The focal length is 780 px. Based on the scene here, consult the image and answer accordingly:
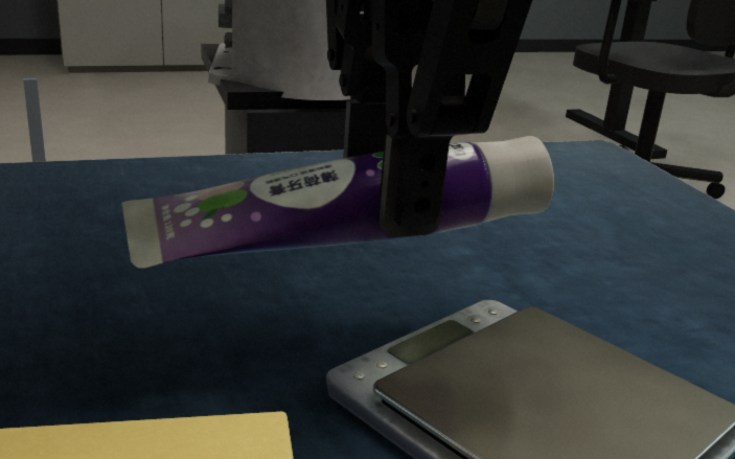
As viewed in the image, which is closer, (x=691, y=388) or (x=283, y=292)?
(x=691, y=388)

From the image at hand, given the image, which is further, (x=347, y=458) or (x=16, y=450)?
(x=347, y=458)

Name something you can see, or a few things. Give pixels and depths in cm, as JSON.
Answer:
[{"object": "digital scale", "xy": [460, 420], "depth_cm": 26.6}, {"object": "toothpaste tube", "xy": [320, 190], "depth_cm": 28.3}]

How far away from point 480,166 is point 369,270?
12.1 cm

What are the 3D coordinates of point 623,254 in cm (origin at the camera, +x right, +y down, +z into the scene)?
(14.5, 1.4, 44.3)

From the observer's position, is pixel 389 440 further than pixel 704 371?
No

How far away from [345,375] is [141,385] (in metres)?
0.08

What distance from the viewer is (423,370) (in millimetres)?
293

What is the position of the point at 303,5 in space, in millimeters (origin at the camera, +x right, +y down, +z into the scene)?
(-53, -186, 653)

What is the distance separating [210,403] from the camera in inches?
11.55

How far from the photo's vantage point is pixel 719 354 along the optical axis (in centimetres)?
35.0

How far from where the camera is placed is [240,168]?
1.733 feet

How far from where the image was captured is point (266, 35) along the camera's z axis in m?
0.67

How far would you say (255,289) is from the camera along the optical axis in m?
0.38

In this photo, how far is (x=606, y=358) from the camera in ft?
1.02

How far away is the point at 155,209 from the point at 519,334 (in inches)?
6.03

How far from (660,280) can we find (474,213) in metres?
0.17

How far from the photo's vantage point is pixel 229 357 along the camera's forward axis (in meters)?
0.32
